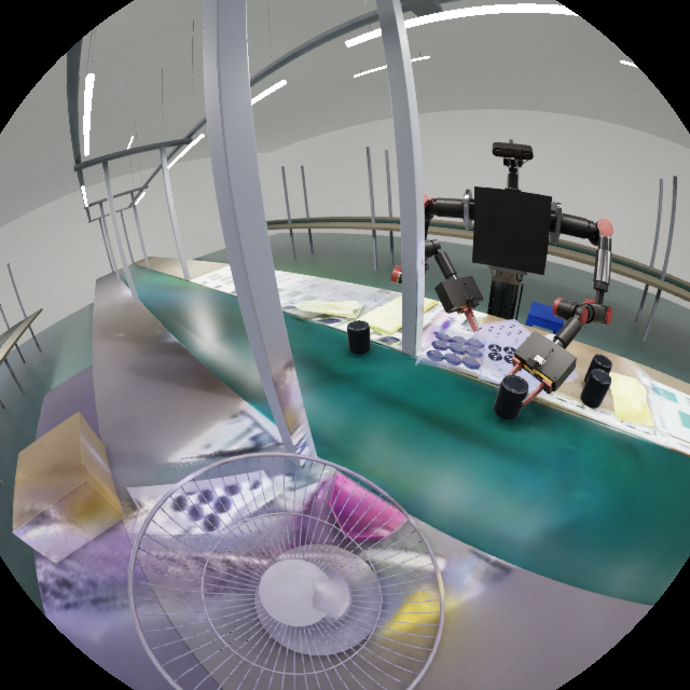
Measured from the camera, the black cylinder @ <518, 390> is 0.52 metres away.
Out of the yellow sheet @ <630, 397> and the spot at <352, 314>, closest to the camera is the yellow sheet @ <630, 397>.
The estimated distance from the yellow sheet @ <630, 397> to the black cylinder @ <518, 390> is 0.47 metres.
